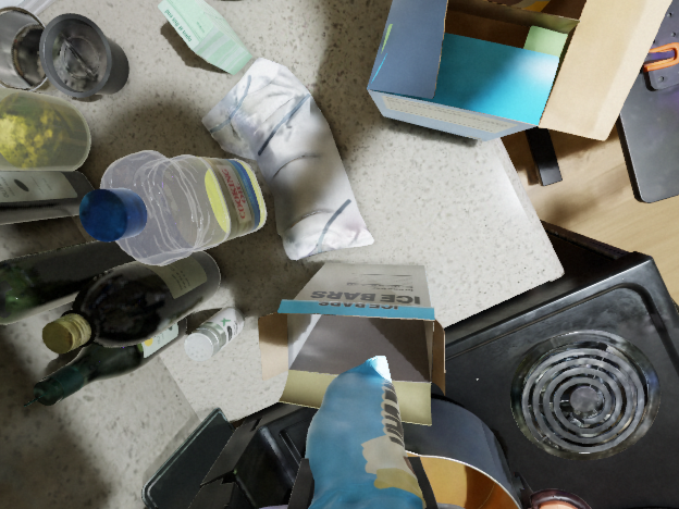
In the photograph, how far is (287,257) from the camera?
0.593 meters

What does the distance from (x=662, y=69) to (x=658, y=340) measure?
36.7 cm

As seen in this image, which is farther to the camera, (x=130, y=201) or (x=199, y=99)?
(x=199, y=99)

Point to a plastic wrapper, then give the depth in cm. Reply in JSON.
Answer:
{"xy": [354, 423], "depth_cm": 17.1}

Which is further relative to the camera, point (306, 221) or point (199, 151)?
point (199, 151)

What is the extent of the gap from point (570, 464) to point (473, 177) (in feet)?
1.361

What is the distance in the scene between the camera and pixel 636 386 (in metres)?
0.496

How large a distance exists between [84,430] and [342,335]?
335mm

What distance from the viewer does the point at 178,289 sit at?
49.8 cm

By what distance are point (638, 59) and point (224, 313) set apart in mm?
545

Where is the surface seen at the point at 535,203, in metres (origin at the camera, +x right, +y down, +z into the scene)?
(0.668, -0.172, 1.334)

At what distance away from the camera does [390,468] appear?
12.9 cm

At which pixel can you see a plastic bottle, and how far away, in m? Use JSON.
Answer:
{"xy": [186, 196], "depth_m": 0.376}

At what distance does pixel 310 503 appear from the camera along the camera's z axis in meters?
0.118

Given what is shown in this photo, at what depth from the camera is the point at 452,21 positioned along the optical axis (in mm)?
335

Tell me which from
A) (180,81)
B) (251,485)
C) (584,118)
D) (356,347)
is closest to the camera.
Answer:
(584,118)

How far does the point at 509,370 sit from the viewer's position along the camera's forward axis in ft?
1.728

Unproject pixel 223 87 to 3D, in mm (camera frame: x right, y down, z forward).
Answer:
(-160, -232, 559)

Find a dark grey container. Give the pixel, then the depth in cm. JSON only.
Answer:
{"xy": [72, 51], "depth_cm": 52.7}

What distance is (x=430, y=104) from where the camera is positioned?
341mm
